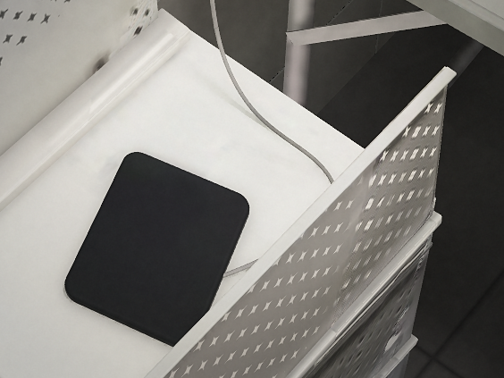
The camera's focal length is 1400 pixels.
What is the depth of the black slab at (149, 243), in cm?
115.5
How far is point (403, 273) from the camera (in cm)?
116.1
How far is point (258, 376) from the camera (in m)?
1.013
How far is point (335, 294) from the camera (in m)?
1.051
